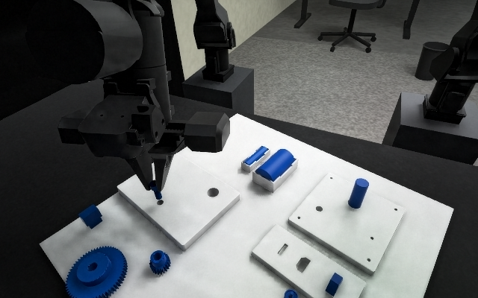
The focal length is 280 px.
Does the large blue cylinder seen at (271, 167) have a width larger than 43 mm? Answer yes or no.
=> no
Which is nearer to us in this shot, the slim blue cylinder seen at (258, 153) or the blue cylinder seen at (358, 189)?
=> the blue cylinder
